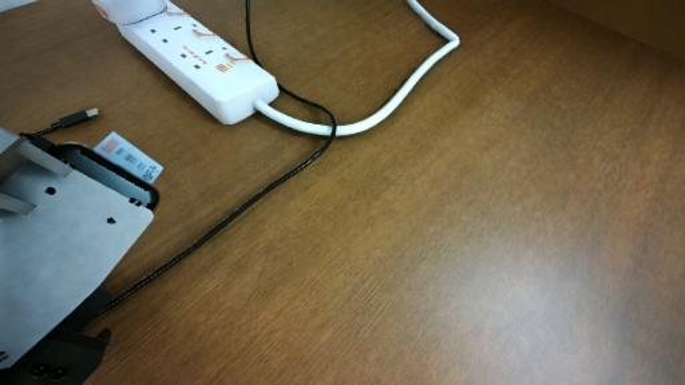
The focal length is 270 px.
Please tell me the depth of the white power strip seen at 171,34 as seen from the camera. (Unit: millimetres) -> 270
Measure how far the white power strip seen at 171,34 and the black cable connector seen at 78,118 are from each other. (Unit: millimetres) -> 116
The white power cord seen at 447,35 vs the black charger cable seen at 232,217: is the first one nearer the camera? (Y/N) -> N
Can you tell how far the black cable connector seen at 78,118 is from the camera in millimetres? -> 240
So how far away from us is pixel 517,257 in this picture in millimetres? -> 205
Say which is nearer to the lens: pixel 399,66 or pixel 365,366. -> pixel 365,366
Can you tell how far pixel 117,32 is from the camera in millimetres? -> 313
